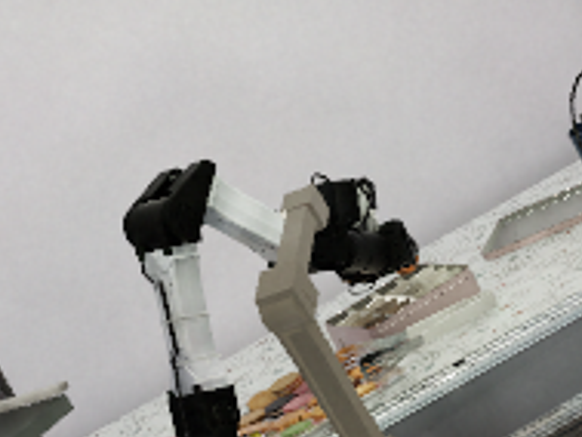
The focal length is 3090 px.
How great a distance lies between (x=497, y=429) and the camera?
149.53 inches

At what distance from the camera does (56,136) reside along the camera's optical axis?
4.775 meters

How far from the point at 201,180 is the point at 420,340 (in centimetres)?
42.2

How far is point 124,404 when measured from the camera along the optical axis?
4.836 metres

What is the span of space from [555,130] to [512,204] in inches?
6.59

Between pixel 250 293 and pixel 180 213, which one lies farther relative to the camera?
pixel 250 293

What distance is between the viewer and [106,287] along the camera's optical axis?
481.3 centimetres

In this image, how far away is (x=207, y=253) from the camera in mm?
4847

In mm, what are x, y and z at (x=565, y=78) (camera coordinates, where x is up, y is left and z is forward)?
(225, -439, 4960)

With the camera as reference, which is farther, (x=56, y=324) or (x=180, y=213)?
(x=56, y=324)

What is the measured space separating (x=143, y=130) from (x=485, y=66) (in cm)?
56.2

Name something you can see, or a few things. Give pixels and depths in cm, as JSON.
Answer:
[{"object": "box lid", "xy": [540, 223], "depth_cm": 467.3}]

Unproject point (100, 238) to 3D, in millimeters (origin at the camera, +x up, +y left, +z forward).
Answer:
(-31, 297, 4804)

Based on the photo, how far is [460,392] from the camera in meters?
4.020

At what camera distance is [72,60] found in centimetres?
477.0

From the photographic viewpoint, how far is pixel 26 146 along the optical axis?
4.764m

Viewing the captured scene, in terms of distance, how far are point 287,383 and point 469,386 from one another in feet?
1.414
